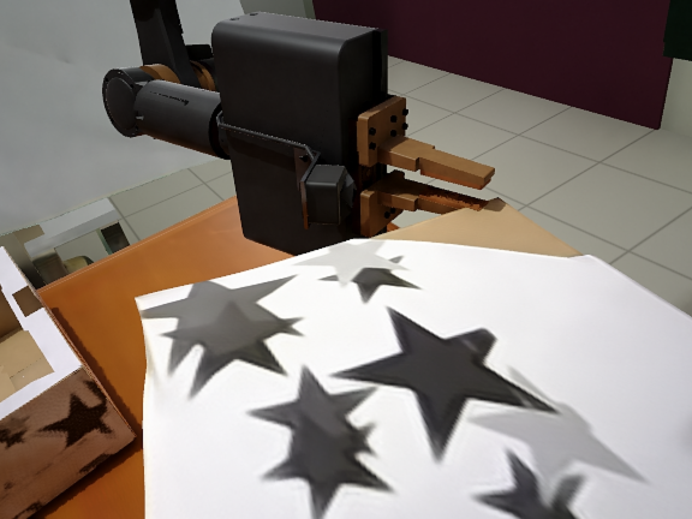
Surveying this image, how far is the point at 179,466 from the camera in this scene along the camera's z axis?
0.495 ft

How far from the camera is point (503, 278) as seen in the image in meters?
0.23

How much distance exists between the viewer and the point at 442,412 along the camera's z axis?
164mm

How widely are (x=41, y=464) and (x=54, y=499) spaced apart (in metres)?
0.05

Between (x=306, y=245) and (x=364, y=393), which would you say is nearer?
(x=364, y=393)

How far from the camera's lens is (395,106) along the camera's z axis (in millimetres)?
295

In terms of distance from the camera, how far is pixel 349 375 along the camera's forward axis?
0.17 metres

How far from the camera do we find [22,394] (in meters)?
0.44

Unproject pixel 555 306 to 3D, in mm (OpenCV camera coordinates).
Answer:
(80, 18, 212)

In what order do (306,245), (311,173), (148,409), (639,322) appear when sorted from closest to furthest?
1. (148,409)
2. (639,322)
3. (311,173)
4. (306,245)

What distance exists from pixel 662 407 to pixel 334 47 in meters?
0.20

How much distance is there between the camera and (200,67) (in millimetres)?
451

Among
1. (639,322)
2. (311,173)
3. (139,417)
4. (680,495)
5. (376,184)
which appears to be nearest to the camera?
(680,495)

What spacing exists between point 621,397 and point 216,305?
0.14m

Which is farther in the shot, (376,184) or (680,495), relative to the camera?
(376,184)

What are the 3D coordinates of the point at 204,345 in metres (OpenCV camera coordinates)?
(-0.047, 0.028, 0.184)

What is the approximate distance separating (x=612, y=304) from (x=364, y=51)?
168 millimetres

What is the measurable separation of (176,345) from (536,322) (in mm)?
128

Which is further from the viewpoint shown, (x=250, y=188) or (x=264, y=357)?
(x=250, y=188)

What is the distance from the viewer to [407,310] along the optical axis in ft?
0.68

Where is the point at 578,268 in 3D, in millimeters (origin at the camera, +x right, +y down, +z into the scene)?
(98, 4, 234)

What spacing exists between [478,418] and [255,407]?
6.6 cm

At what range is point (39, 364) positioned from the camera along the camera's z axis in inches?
24.72
